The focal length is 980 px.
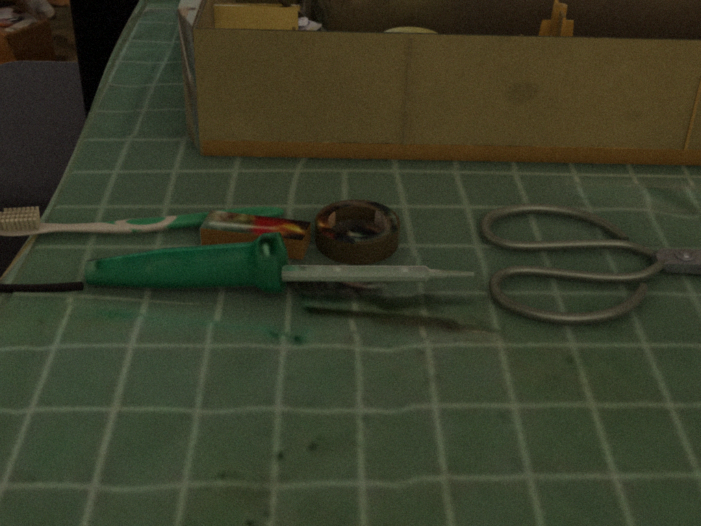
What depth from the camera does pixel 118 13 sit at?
4.621 feet

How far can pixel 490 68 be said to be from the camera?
731mm

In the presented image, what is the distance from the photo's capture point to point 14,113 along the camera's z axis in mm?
1573

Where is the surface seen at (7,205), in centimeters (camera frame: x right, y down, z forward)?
(-48.3, -8.1, 138.2)

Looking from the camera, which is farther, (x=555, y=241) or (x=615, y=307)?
(x=555, y=241)

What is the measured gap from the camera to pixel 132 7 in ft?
4.634

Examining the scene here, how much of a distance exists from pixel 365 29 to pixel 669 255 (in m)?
0.322

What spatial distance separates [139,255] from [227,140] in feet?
0.599

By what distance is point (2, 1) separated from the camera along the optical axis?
2.254m

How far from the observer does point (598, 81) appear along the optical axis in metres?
0.736

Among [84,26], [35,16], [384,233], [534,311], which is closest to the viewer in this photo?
[534,311]

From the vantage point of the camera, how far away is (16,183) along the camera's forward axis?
54.53 inches

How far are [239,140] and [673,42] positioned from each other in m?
0.333

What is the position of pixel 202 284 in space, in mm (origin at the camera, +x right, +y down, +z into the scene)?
(-92, 13, 607)

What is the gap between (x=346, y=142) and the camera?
765 millimetres

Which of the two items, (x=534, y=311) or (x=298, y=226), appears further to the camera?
(x=298, y=226)

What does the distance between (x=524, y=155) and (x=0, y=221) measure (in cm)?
39.3
